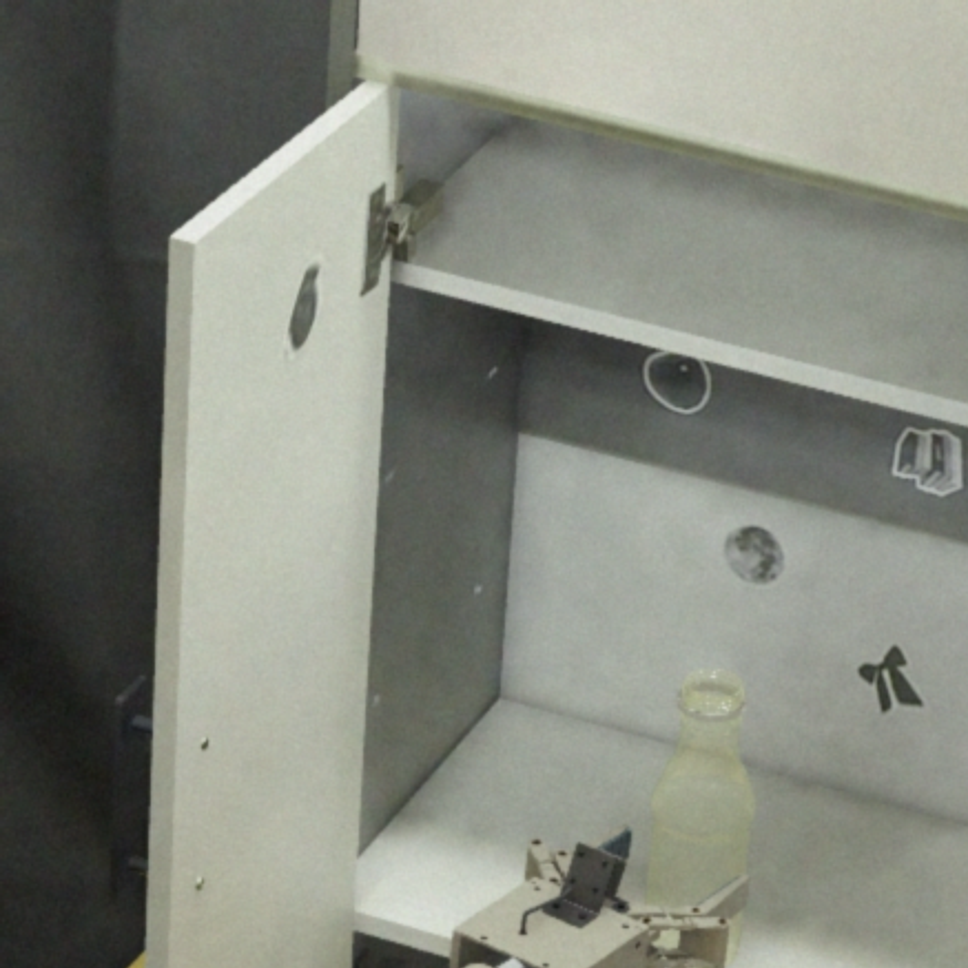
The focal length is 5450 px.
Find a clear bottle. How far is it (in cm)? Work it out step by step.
Position in the image: (678, 873)
Edge pixels: (656, 786), (752, 792)
Size in the image = sqrt((752 - 656)**2 + (792 - 786)**2) = 96 px
Physical size ~ 5.7 cm
Distance from the camera = focal length * physical size / size in the image = 5450 * 5.7 / 96 = 323.6 cm
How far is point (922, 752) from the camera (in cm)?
339.3
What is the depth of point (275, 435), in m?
2.958
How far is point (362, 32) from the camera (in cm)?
297.1
